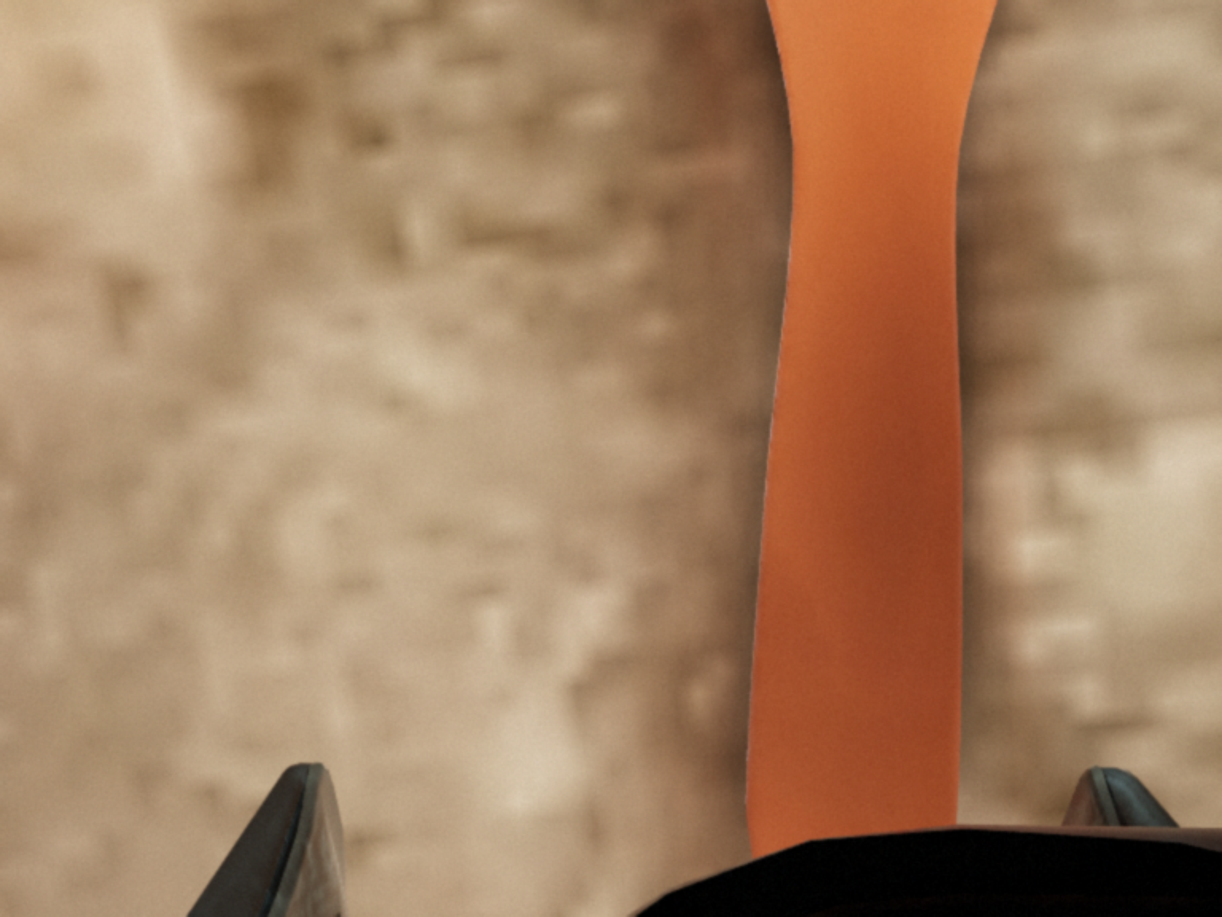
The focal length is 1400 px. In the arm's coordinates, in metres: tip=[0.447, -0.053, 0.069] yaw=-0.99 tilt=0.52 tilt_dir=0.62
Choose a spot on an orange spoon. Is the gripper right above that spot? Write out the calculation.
Orange spoon: at (877, 567)
Spot straight below the gripper: (683, 657)
Offset right in the image ≈ 0.020 m
Offset up in the image ≈ 0.014 m
Image right, in the arm's axes = (cos(yaw), sin(yaw)) = (cos(-0.99), sin(-0.99)) = (0.549, -0.836)
Image up, in the arm's axes = (-sin(yaw), cos(yaw)) = (0.836, 0.549)
Move = offset right × image right + offset up × image up = 0.020 × (0.549, -0.836) + 0.014 × (0.836, 0.549) = (0.023, -0.009) m
Target = tip + move = (0.447, -0.053) + (0.023, -0.009) = (0.470, -0.062) m
Length of the move = √(0.023² + (-0.009)²) = 0.025 m
Lined up (within 0.02 m)? 0.025 ≥ 0.02, so no
